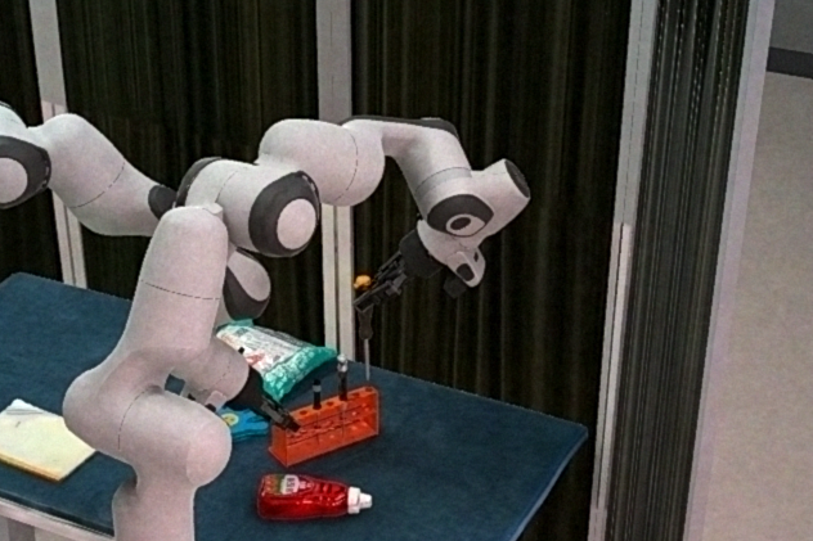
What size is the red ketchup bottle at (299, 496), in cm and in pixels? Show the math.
True span ≈ 17.6 cm
Opposite edges: (258, 496), (371, 496)
Span in the image = 371 − 258 = 113 px
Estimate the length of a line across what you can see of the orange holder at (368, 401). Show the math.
True span ≈ 18.9 cm
Opposite edges: (272, 445), (377, 407)
Span in the image = √((377 − 272)² + (445 − 407)²) = 112 px
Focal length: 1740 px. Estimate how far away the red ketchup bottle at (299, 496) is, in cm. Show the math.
Depth = focal length × true span ÷ span in the image = 1740 × 17.6 ÷ 113 = 271.0 cm
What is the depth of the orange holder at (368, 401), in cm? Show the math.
Depth = focal length × true span ÷ span in the image = 1740 × 18.9 ÷ 112 = 293.6 cm
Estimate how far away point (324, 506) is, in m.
2.696
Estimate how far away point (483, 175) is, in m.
2.591
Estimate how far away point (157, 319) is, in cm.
225.8
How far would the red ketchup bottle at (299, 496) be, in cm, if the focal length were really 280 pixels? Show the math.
Depth = focal length × true span ÷ span in the image = 280 × 17.6 ÷ 113 = 43.6 cm
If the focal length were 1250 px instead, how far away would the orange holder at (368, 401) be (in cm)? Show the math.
Depth = focal length × true span ÷ span in the image = 1250 × 18.9 ÷ 112 = 210.9 cm
